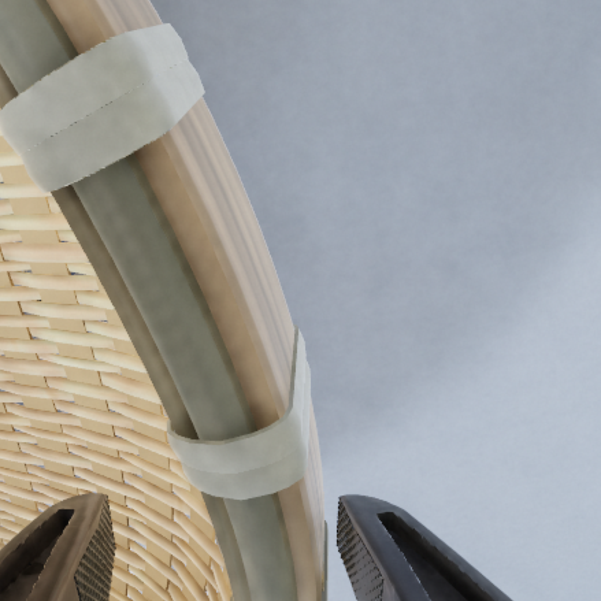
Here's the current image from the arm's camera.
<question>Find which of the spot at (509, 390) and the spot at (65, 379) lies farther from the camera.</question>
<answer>the spot at (509, 390)</answer>
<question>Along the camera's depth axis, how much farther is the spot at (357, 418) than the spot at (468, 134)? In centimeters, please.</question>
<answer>4.4 centimetres</answer>
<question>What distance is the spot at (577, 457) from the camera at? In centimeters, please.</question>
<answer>19.4 centimetres</answer>
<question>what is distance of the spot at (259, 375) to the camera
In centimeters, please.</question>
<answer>4.5 centimetres</answer>
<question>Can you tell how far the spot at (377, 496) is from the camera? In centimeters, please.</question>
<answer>20.6 centimetres</answer>
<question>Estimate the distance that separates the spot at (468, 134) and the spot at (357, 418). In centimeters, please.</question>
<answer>8.8 centimetres</answer>
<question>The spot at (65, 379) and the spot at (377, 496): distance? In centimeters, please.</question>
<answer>11.2 centimetres</answer>
